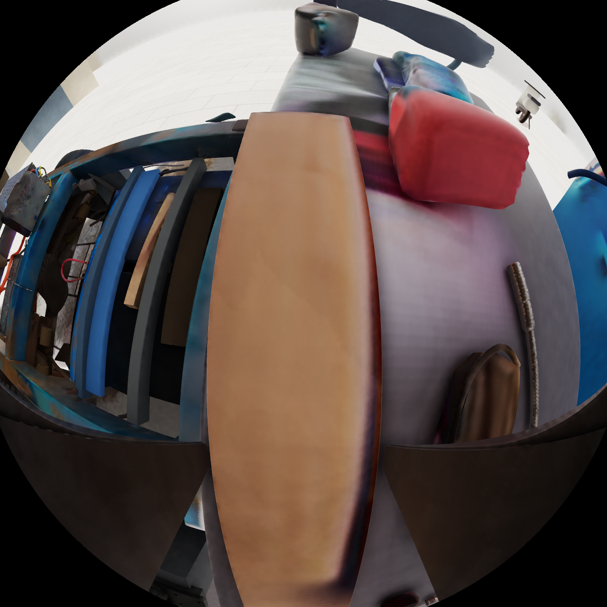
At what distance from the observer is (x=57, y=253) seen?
53.3 centimetres

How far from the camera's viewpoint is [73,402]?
231mm

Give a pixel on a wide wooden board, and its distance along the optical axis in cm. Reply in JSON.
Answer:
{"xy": [299, 453], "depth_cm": 6.5}

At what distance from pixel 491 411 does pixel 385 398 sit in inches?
2.26

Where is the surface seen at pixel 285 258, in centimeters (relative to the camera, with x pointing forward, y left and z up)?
(7.9, 0.7, 1.6)

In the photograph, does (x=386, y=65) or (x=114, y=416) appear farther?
(x=114, y=416)

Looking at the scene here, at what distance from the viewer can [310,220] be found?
3.28 inches

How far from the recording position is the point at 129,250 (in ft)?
1.15

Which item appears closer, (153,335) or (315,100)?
(315,100)

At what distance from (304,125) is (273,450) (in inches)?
6.01

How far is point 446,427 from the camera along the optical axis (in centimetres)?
7.9

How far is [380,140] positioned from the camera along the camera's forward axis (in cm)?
12.5

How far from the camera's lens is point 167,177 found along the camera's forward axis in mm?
405

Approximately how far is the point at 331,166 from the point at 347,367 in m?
0.09

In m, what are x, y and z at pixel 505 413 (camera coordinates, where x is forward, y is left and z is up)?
(0.073, -0.104, -0.057)

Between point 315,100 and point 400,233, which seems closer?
point 400,233

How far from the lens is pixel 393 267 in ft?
0.33

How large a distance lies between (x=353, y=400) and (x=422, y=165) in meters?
0.12

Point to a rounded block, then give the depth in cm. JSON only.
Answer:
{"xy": [321, 48], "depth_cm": 15.0}
